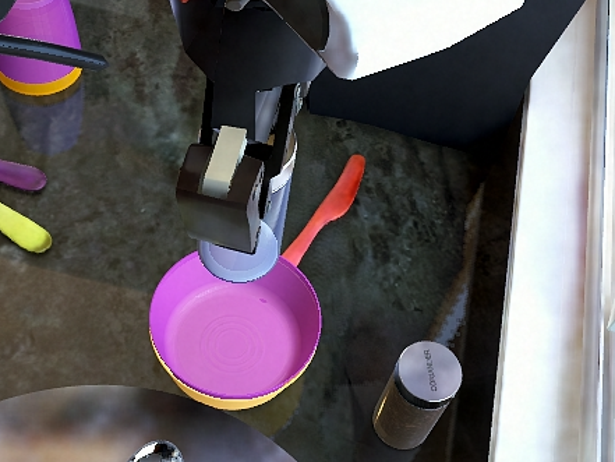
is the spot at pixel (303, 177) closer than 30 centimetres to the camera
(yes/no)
No
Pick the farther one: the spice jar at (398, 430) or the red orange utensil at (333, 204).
The red orange utensil
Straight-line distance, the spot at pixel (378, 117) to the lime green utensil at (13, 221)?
About 32.2 centimetres
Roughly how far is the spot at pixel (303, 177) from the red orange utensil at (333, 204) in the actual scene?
About 3.9 centimetres
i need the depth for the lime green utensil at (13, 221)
About 71.5 centimetres
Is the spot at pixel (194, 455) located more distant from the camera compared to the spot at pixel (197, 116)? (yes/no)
No
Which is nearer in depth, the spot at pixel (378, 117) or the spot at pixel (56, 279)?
The spot at pixel (56, 279)
